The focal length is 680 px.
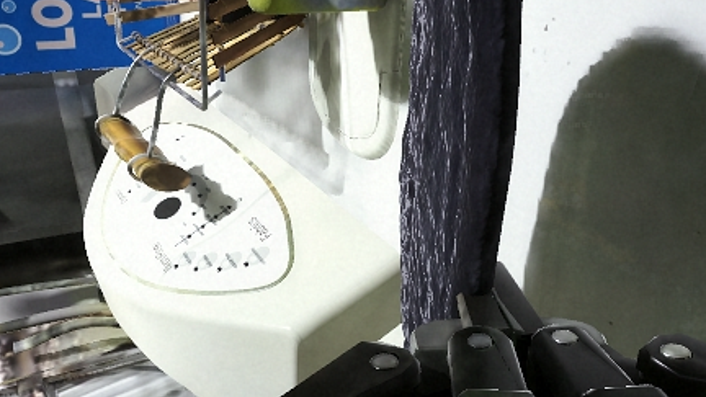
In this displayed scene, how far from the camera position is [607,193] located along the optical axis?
0.957 ft

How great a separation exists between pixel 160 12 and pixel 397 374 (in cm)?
59.7

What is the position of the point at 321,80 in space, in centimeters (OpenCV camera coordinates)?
(-2.2, -8.4, 48.9)

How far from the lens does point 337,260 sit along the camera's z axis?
1.490ft

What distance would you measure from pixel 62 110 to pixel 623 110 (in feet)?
3.132

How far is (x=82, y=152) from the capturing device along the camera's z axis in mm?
1078

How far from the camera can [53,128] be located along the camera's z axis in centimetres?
105.2

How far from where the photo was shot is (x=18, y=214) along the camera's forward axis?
1.105m

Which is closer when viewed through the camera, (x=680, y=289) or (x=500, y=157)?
(x=500, y=157)

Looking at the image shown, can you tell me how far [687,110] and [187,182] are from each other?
378 mm

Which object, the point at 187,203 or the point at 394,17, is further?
the point at 187,203

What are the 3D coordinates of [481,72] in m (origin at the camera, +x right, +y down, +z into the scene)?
(0.025, -0.024, 0.131)

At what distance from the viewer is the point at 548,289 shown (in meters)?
0.333

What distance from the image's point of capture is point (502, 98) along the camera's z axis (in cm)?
13.0

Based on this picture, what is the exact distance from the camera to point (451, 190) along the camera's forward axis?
155 mm

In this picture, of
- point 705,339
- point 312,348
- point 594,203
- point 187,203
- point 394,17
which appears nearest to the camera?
point 705,339

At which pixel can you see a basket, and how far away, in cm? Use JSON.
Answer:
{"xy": [267, 33], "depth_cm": 46.4}

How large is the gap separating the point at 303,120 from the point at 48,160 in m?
0.681
